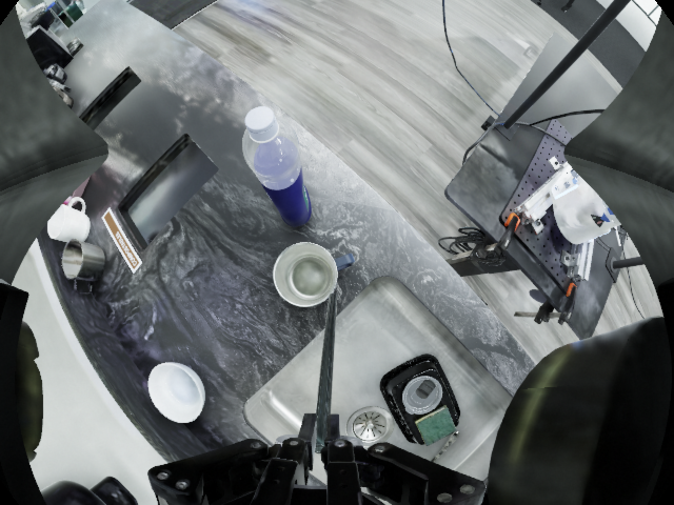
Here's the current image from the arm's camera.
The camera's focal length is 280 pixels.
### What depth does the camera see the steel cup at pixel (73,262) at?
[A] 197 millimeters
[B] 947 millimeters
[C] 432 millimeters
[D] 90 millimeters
C

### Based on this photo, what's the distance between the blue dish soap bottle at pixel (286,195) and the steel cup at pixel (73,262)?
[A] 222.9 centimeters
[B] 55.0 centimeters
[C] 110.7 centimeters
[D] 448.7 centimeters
B

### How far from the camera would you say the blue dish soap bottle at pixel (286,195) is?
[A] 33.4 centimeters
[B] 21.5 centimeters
A

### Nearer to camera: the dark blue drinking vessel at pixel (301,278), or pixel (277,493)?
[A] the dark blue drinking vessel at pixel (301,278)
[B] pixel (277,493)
B

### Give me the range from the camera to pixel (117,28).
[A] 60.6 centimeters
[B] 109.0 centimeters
A

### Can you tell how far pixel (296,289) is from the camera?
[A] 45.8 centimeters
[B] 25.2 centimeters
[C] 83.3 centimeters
A

